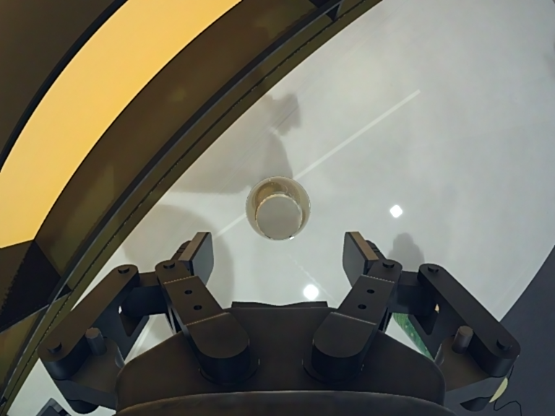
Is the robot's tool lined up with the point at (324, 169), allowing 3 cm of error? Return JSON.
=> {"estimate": false}
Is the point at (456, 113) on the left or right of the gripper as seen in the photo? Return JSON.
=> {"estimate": "right"}
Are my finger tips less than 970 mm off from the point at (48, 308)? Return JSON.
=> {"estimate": true}
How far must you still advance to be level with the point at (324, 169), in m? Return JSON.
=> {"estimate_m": 0.227}
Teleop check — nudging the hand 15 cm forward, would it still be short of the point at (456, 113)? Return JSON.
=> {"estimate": true}
